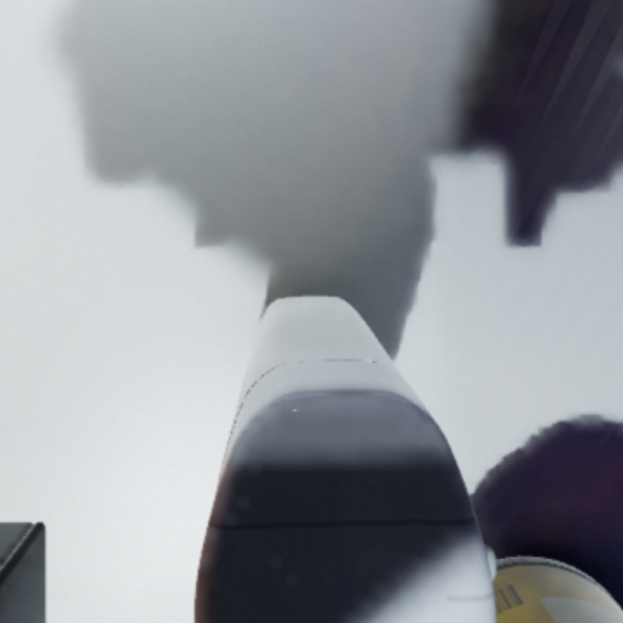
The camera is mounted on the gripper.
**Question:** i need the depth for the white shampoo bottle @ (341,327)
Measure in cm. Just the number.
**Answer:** 14.4

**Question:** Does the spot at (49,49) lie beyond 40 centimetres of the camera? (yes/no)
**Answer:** no

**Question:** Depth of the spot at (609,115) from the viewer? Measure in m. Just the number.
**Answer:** 0.205

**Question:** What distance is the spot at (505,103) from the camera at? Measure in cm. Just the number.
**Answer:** 20.4

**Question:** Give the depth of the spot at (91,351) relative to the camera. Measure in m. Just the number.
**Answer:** 0.207

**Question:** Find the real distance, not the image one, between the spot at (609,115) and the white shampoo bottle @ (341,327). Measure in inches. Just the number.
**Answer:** 4.0

